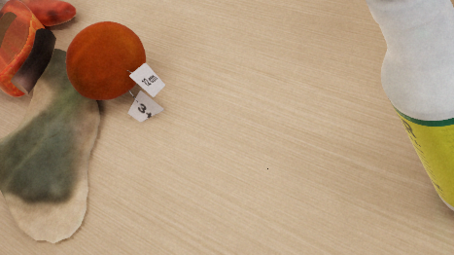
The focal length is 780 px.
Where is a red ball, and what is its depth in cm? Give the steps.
Pixel: (96, 53)
Edges: (86, 27), (138, 120)
Apparent span = √((138 - 86)² + (120 - 27)²) = 107 px
True span ≈ 9.8 cm
Depth = focal length · true span / apparent span = 780 · 9.8 / 107 = 71.4 cm
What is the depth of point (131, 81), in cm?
70.2
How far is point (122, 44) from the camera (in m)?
0.694
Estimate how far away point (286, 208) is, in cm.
56.0
